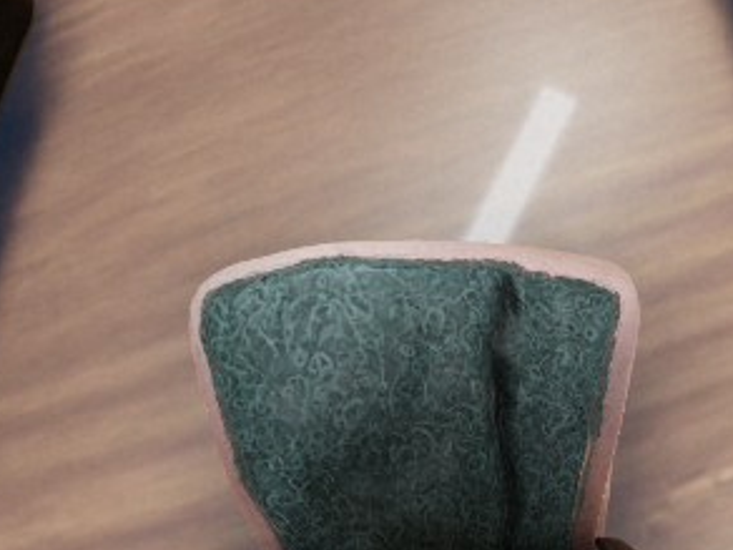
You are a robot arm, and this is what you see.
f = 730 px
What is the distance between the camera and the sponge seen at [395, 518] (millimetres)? The depth is 73 mm.
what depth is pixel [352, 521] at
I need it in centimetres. Close to 7.3 cm.
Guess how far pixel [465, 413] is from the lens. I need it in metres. 0.072 m from the camera.
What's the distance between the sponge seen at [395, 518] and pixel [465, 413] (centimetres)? I'd say 1.3 cm.
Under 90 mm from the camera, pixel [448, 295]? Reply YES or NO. YES
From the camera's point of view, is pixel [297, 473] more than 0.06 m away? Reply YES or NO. YES
